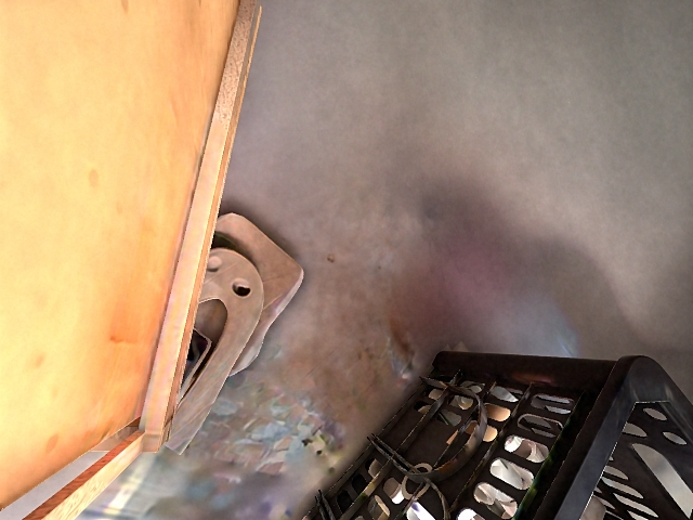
Q1. Of the point at <91, 93> and the black plastic basket at <573, 470>, which has the smaller depth? Return JSON.
A1. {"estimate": "point at <91, 93>"}

Q2. Say the depth of the point at <35, 470>. [centimetres] Roughly is fine. Return JSON.
A2. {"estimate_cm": 10}

Q3. I want to know how far the point at <525, 380> is from the camera. [centimetres] Roughly is fine. Return JSON.
A3. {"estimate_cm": 25}

Q4. Distance between the point at <22, 146> and the point at <582, 498> please
[centimetres] Roughly is fine. Return JSON.
A4. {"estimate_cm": 27}

Q5. I'm wondering how far the point at <91, 93> is from the black plastic basket at <573, 470>. [centimetres] Roughly is fine. Return JSON.
A5. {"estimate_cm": 27}

Q6. What's the depth of the point at <582, 498> in this frame (centimetres)? Roughly is fine. Return JSON.
A6. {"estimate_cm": 16}

Q7. How far is the point at <18, 75> from me, looking through this camera (centimetres)? Roughly is fine. Return JSON.
A7. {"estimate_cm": 7}

